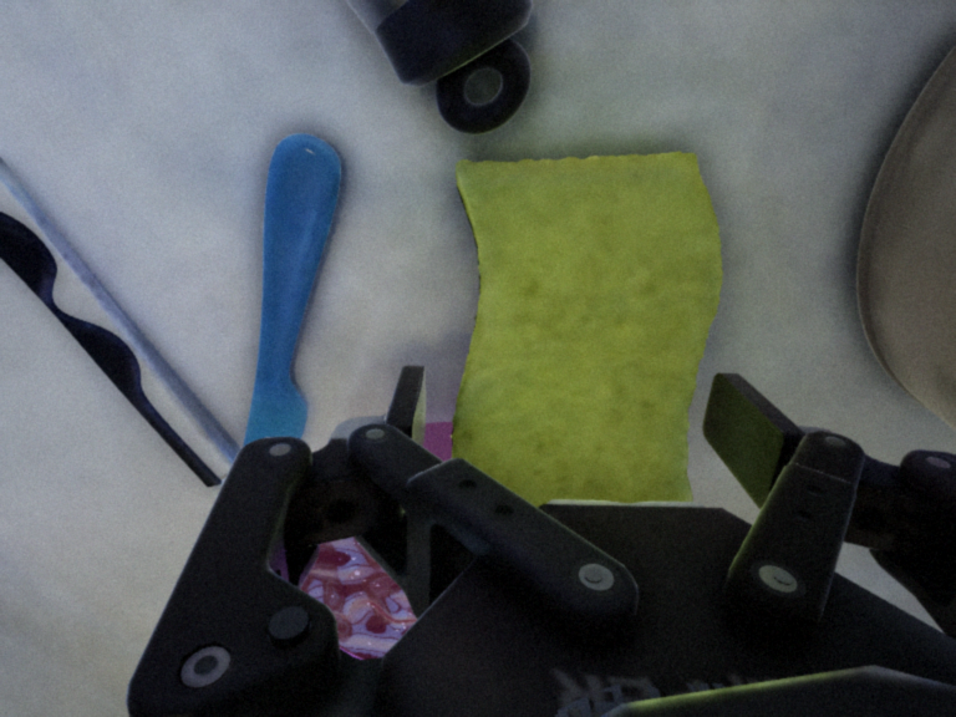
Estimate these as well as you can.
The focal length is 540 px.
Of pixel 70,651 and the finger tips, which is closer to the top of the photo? the finger tips
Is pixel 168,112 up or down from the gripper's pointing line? up
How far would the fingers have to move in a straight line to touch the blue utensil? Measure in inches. about 4.0 inches
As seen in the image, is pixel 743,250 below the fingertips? no
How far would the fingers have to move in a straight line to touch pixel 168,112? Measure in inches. about 5.8 inches
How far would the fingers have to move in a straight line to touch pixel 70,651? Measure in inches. about 12.1 inches
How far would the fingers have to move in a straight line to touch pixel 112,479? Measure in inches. about 8.3 inches
